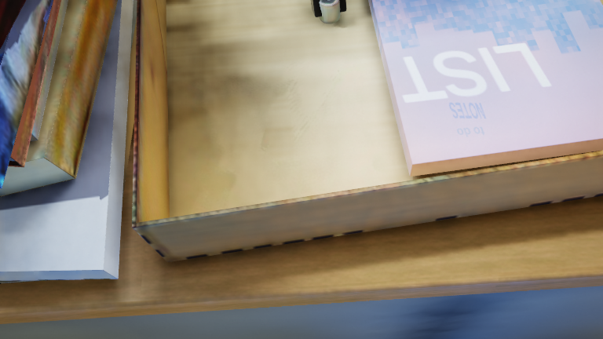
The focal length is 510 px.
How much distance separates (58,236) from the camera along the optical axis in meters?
0.374

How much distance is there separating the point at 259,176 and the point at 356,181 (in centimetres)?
8.4

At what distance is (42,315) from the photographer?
0.422 meters

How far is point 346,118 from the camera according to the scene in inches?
18.33

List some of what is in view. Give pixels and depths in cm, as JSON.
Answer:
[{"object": "wooden tray", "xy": [262, 154], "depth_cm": 45.5}, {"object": "white book", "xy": [51, 236], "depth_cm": 37.5}]

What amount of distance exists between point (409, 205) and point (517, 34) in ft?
0.697

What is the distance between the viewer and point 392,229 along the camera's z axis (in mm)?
417

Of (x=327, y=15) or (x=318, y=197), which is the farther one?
(x=327, y=15)

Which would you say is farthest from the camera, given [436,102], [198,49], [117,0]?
[198,49]

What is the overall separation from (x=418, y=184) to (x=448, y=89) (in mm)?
137

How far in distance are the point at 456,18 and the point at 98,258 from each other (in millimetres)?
379

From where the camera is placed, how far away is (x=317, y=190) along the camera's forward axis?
434 millimetres

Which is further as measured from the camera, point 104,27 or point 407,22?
point 407,22

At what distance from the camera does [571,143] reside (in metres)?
0.413

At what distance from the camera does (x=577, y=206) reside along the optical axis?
1.356ft

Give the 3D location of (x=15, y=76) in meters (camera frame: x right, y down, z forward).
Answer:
(-0.175, -0.057, 0.312)

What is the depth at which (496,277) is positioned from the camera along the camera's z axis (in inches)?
15.45

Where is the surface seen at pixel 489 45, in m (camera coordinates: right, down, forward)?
(0.172, -0.114, 0.468)
